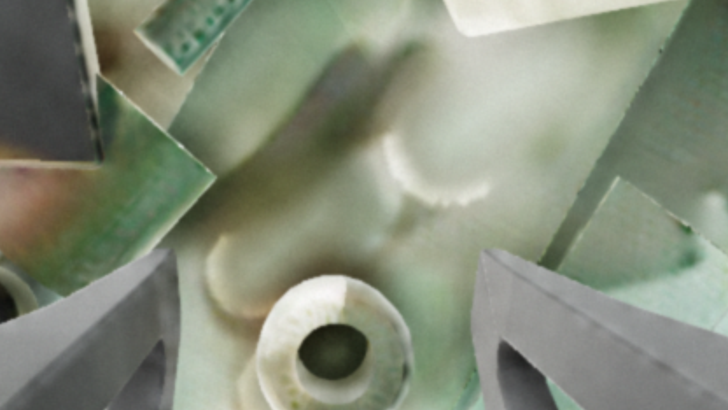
the spot at (72,93) distance from lens - 100mm.
the spot at (76,333) or the spot at (27,130) nearer camera - The spot at (76,333).
the spot at (620,358) distance to camera - 71mm.
depth to the spot at (307,372) - 127mm.
